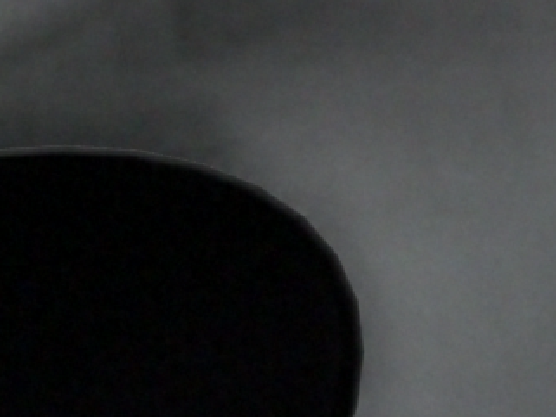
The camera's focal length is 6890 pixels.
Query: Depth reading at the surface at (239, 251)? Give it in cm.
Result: Approx. 61.2 centimetres.
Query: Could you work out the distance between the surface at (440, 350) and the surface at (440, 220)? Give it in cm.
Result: Approx. 1.2 centimetres.
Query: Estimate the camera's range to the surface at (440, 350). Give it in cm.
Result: Approx. 63.7 centimetres.
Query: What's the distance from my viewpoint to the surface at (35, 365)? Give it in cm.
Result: Approx. 60.7 centimetres.
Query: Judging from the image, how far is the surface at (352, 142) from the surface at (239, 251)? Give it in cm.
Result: Approx. 3.2 centimetres.
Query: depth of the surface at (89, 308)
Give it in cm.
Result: Approx. 60.9 centimetres.
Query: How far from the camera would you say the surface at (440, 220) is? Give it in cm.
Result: Approx. 63.9 centimetres.
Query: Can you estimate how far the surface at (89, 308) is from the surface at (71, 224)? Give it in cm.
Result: Approx. 0.8 centimetres.
